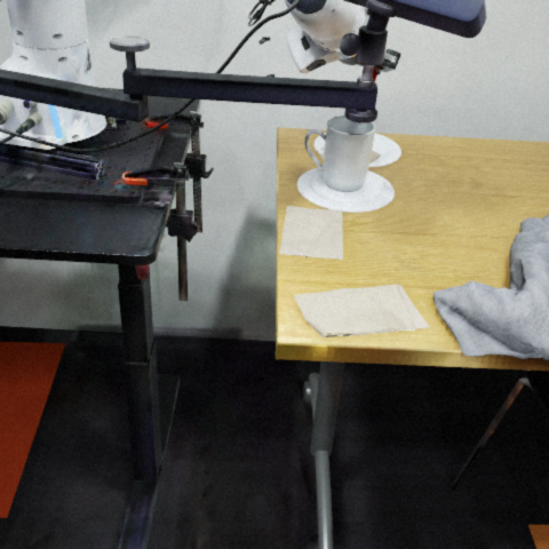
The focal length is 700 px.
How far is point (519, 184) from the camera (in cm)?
143.3
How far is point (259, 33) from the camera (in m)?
1.64
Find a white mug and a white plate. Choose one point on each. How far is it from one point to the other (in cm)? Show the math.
White mug: pixel (341, 165), depth ≈ 129.9 cm
White plate: pixel (392, 151), depth ≈ 152.0 cm
Gap across the image ≈ 14.5 cm
Depth gap = 152.0 - 129.9 = 22.1 cm
Straight-line distance = √(gap across the image² + depth gap²) = √(14.5² + 22.1²) = 26.4 cm
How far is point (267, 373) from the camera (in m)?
2.06
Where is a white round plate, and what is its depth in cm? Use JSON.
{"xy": [375, 199], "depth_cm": 133.6}
